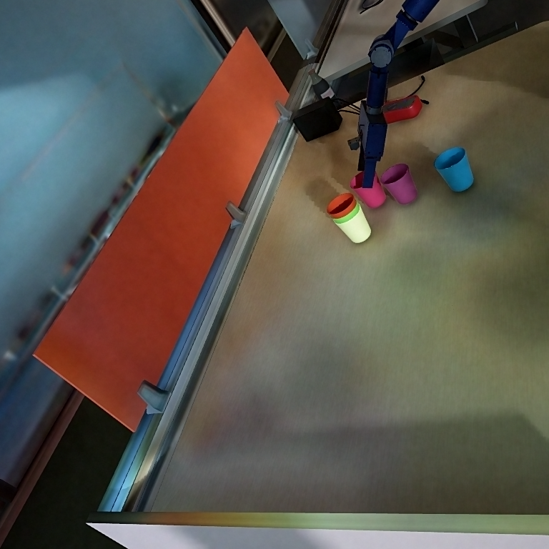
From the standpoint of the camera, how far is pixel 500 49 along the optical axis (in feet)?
5.688

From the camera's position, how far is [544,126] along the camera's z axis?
4.452 feet

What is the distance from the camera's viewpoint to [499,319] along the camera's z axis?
1043 mm

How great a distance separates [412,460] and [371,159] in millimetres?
737

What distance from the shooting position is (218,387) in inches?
54.34

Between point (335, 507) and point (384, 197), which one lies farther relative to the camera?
point (384, 197)

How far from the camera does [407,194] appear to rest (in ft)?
4.680

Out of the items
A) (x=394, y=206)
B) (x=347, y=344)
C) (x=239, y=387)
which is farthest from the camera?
(x=394, y=206)

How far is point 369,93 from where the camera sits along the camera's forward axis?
1345 millimetres

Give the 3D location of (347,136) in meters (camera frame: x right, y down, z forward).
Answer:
(0.249, -0.471, 1.925)

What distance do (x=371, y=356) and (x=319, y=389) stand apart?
0.129 metres

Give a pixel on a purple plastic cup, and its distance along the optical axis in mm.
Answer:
[399,188], 1412 mm

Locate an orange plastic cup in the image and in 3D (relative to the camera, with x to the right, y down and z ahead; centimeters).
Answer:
[335,206], at (15.6, -17.5, 144.7)

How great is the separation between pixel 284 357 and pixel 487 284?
477 mm

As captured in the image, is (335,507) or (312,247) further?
(312,247)

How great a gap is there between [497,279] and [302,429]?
0.486 metres

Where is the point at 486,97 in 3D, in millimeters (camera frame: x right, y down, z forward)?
(597, -498, 1592)

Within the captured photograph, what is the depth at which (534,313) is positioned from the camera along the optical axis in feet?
3.310

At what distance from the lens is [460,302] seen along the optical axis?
3.694ft

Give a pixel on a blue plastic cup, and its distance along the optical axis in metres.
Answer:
[450, 162], 1.377 metres

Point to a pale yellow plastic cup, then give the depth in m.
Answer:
[362, 232], 1.429 m

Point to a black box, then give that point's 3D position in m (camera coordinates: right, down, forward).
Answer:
(315, 116), at (0.144, -0.555, 1.983)
